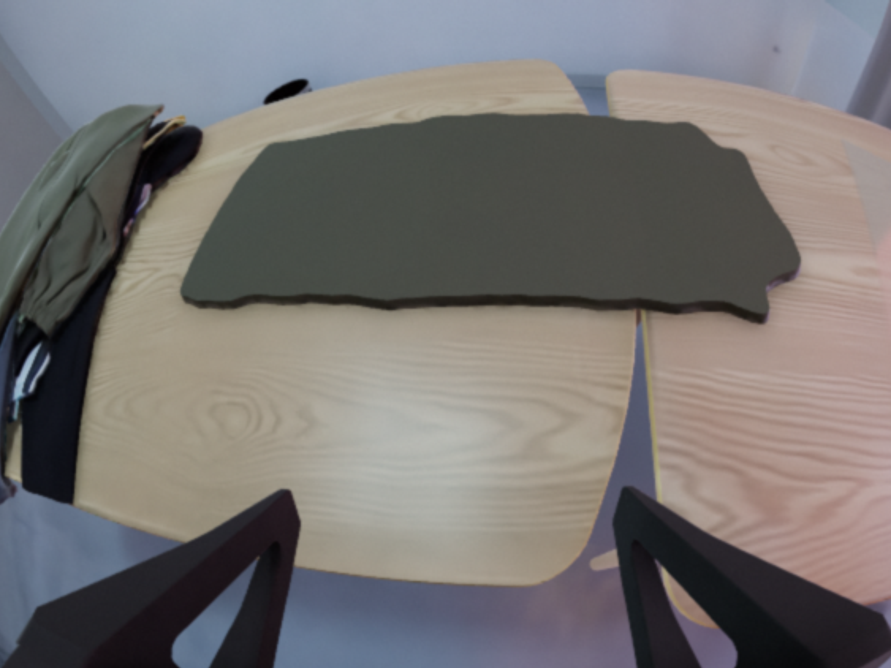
**which way to nudge the arm for the point at (567, 124), left or right**
right

**Compute the distance between the fingertips and the dark olive slab seen at (399, 227). Round it.**
28 centimetres

**State whether the point at (556, 489) appears left or right of the gripper.**
right

**How should I move, left or right, to get my gripper in line with the point at (499, 428)?**
right

**Going by the picture from the wrist, should the gripper shift up or shift down to point at the point at (567, 124)?**
up

